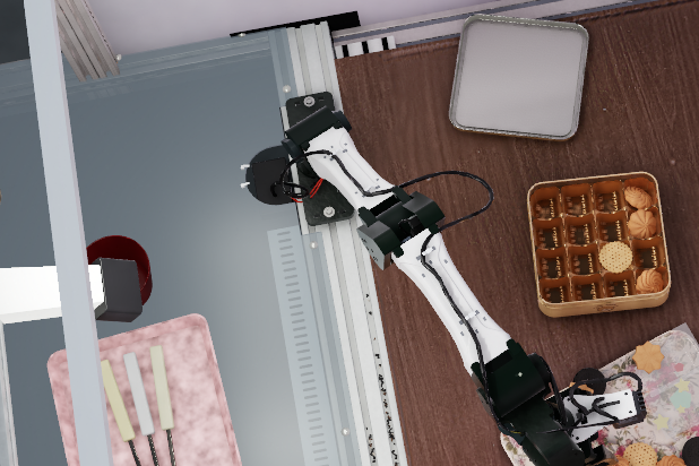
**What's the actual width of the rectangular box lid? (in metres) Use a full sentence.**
The estimated width of the rectangular box lid is 0.19 metres.

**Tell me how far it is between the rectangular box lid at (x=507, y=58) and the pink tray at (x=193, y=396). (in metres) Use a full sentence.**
The segment joining the rectangular box lid at (x=507, y=58) and the pink tray at (x=193, y=396) has a length of 0.67 metres.

